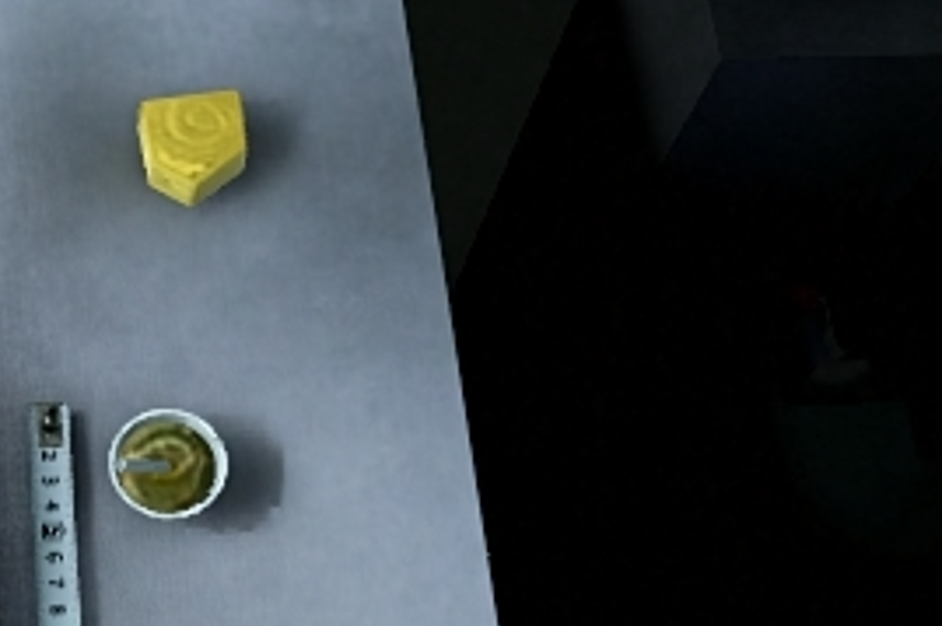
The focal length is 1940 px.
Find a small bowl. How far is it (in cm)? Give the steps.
Location: (148, 480)
Opposite edges: (168, 410), (168, 516)
Size in the image = 516 − 410 = 106 px
Real size ≈ 4.1 cm
Depth = focal length × real size / size in the image = 1940 × 4.1 / 106 = 75.0 cm
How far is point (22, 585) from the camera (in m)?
0.71
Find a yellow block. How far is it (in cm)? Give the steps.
Location: (169, 138)
Opposite edges: (187, 94), (200, 198)
Size in the image = √((200 − 187)² + (198 − 94)²) = 105 px
Real size ≈ 4.4 cm
Depth = focal length × real size / size in the image = 1940 × 4.4 / 105 = 81.3 cm
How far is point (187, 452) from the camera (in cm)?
71.7
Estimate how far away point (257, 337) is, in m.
0.76
